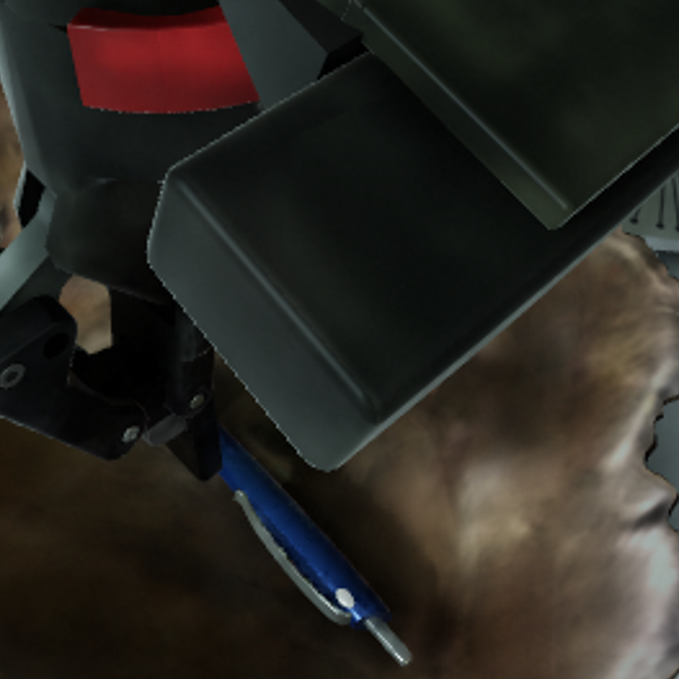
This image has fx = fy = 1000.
[request] Does pixel (174,311) fall at a range of less than 50 cm from the camera? Reply YES or NO.
[reply] YES
[request] Out of the pen at (331,592) and pixel (223,215), which one is the farther away?
[reply] the pen at (331,592)
[request] what depth is pixel (287,677) at
[reply] approx. 27.5 cm
[request] What is the distance between the camera and pixel (148,73)?
[reply] approx. 14.0 cm
[request] Looking at this photo, what's the depth of pixel (241,329)?
[reply] approx. 9.1 cm
